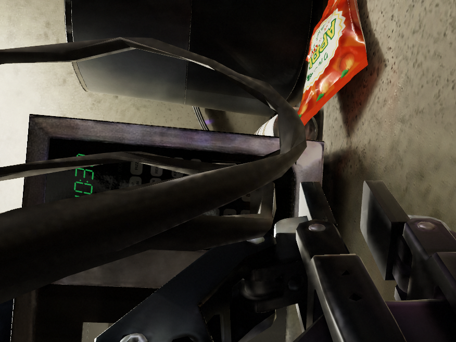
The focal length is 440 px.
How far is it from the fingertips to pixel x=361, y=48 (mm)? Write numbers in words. two hundred twenty-nine millimetres
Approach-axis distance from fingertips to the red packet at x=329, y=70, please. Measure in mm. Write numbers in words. two hundred thirty-nine millimetres
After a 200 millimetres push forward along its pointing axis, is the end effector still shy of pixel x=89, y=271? no
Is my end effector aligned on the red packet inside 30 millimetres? no
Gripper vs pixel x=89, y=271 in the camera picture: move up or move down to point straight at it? down
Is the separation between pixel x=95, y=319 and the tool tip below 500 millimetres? yes
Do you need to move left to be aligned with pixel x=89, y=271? yes
